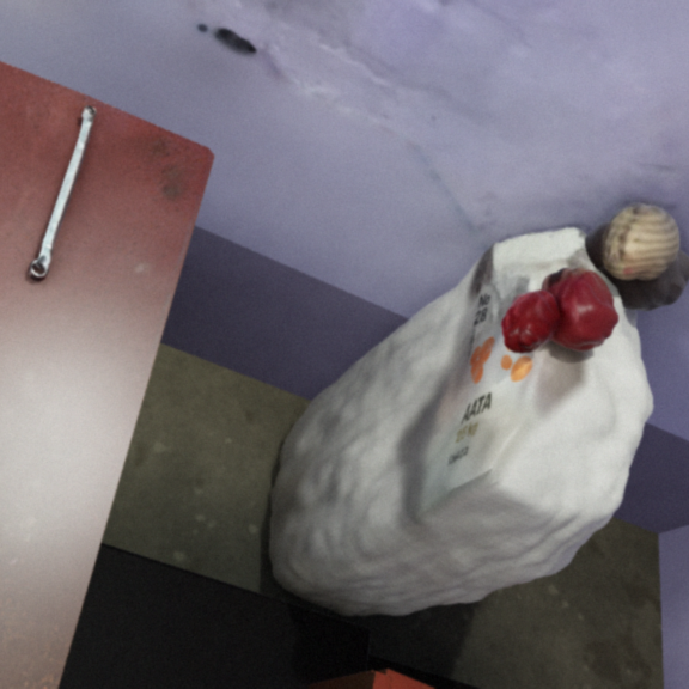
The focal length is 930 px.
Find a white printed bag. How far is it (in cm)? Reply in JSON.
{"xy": [485, 481], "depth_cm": 126.4}
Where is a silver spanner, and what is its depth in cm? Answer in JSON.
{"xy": [44, 251], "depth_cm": 83.6}
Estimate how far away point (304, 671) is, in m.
1.81
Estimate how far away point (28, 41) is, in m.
1.38
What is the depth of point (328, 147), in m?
1.48
